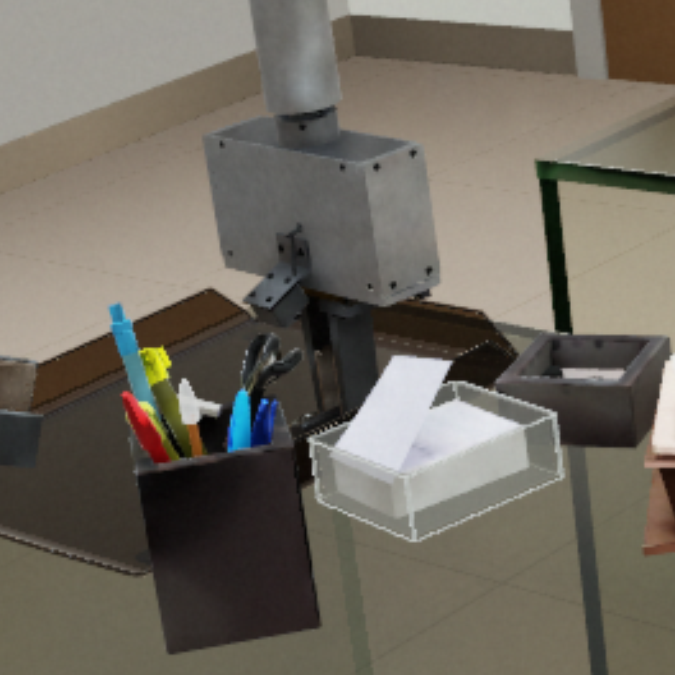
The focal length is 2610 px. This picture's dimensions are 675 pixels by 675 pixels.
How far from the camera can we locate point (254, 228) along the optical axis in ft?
4.981

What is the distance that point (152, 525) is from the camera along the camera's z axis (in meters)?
1.285

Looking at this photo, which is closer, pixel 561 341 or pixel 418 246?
pixel 418 246

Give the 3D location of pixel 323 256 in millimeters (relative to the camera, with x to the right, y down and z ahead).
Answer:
(-8, -45, 1474)

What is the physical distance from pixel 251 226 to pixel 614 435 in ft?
0.793

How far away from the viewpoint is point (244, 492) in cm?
128.6

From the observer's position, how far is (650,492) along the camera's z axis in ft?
4.625

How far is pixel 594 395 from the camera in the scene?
1476mm

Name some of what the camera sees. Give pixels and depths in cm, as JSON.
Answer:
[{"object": "white note sheet", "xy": [392, 418], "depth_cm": 143.5}, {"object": "clear note holder", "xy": [484, 489], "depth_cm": 142.1}]

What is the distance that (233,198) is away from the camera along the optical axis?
1.524m

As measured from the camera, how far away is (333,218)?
1.455m

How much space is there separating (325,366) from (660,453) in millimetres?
256

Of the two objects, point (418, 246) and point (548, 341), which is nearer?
point (418, 246)

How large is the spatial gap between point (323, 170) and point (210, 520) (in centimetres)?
24.9

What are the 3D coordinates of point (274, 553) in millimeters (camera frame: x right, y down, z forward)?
(-31, 108, 1299)

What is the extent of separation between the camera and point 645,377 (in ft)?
4.888

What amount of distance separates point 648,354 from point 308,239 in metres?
0.207
